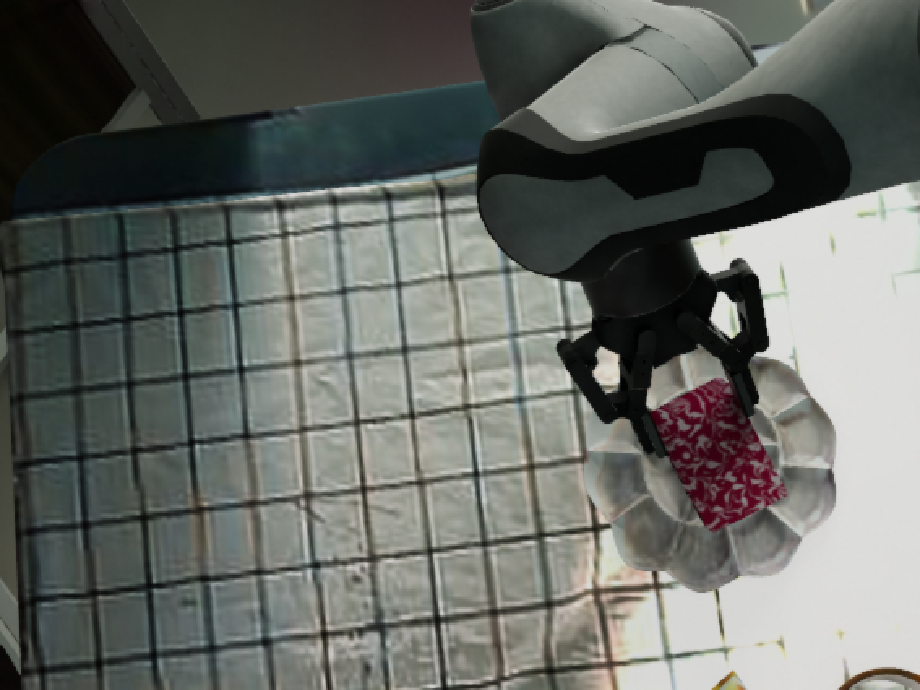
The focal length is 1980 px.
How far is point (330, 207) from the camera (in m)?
1.437
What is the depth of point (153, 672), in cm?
136.0
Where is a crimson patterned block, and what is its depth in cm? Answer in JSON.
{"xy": [726, 437], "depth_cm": 132.0}
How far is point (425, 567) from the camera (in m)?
1.367
